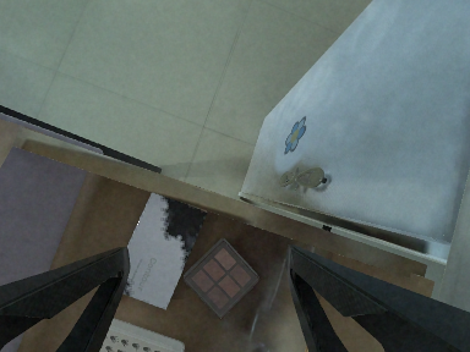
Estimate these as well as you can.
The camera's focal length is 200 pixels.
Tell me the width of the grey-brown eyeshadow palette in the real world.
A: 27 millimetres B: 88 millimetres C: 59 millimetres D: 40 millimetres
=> C
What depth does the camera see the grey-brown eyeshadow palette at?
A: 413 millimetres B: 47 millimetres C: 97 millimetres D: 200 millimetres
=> D
